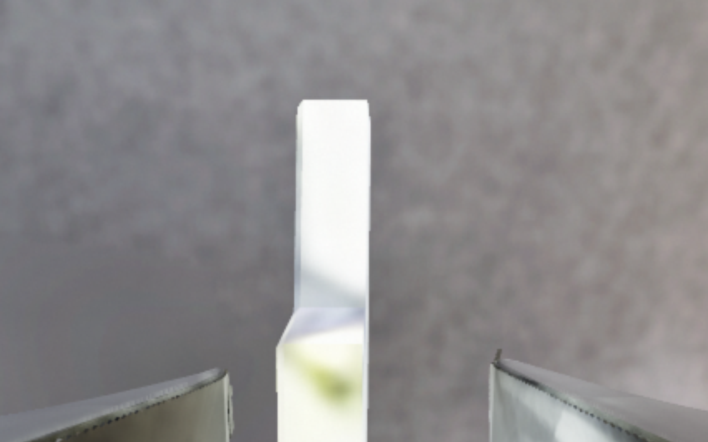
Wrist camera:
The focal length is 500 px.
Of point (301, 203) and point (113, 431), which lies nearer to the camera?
Point (113, 431).
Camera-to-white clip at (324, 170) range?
8.4 centimeters.
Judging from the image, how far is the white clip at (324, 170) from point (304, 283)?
1.9 centimeters.
